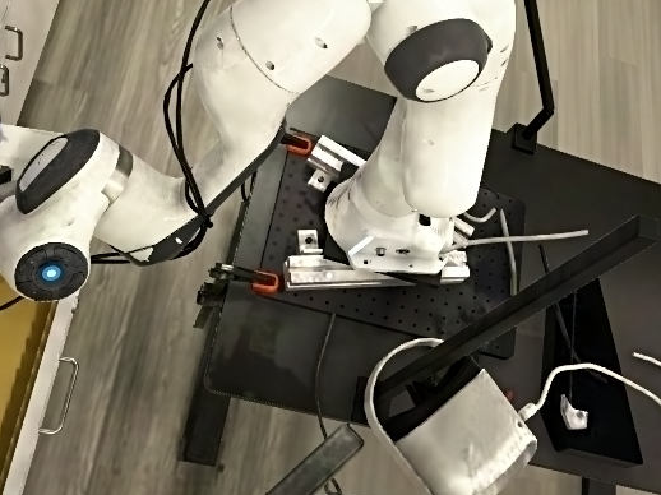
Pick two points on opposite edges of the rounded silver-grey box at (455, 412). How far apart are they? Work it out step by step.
Actual size ~ 16.5 cm
Edge pixels: (395, 460), (494, 383)
Size in pixels = sqrt((494 - 395)**2 + (460 - 383)**2) = 125 px
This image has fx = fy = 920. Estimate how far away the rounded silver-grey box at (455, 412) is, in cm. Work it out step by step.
Depth = focal length * actual size / size in pixels = 920 * 16.5 / 125 = 121.4 cm
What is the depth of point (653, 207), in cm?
184.7
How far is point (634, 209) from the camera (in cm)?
182.5
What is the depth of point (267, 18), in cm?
85.2
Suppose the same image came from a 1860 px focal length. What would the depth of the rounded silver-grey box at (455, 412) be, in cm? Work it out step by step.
Depth = focal length * actual size / size in pixels = 1860 * 16.5 / 125 = 245.5 cm
